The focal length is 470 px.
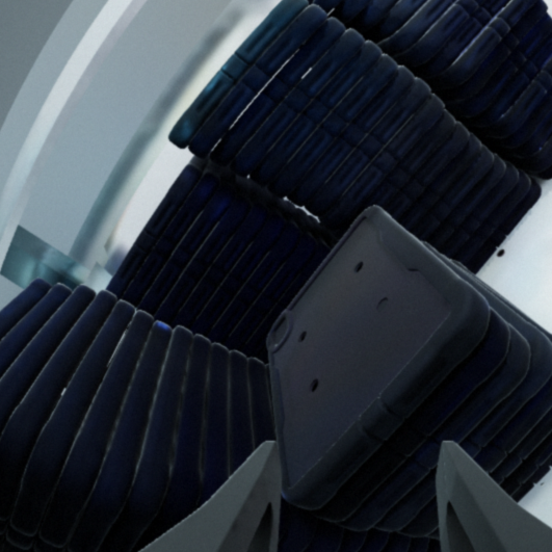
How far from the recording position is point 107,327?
32.1 cm

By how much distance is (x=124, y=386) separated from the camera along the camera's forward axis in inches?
10.82

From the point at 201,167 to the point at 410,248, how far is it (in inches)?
9.08

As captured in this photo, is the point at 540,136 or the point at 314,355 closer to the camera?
the point at 314,355

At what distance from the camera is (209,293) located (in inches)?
16.54

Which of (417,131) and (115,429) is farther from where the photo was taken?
(417,131)

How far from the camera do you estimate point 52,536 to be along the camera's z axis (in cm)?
20.7

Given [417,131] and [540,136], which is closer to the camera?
[417,131]

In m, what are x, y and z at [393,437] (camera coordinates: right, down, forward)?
(0.055, 0.077, 0.207)

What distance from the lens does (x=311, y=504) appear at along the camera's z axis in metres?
0.217

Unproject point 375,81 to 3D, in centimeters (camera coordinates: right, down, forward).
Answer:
(7.1, -15.3, 33.7)

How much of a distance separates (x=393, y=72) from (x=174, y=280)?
0.255 metres

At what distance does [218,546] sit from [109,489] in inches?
6.69

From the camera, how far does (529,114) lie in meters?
0.373

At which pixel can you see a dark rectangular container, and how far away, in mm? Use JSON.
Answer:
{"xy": [411, 320], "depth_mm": 222}

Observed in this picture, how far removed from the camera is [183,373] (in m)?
0.323

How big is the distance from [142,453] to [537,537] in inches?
8.49

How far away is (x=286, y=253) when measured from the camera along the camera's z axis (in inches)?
16.18

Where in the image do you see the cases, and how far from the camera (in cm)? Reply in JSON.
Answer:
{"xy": [442, 177], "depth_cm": 37.8}
